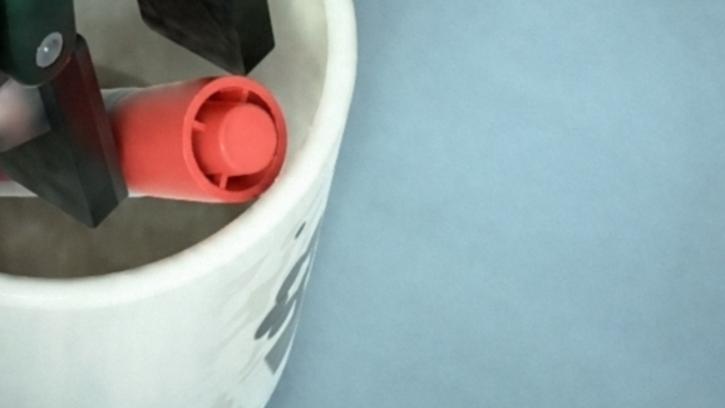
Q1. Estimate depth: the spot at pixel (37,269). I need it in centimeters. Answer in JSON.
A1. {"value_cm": 40}

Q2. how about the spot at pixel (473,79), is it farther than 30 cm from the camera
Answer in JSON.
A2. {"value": true}

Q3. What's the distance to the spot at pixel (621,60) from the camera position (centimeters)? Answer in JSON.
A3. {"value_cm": 43}

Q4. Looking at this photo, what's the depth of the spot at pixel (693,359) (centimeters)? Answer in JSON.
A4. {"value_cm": 41}

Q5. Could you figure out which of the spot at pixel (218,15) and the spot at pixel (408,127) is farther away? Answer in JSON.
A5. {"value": "spot at pixel (408,127)"}

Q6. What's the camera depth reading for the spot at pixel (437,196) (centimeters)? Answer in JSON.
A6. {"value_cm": 42}

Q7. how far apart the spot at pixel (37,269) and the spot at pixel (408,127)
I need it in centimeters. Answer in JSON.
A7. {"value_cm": 8}

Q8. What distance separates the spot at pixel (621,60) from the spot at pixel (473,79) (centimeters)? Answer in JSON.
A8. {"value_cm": 3}

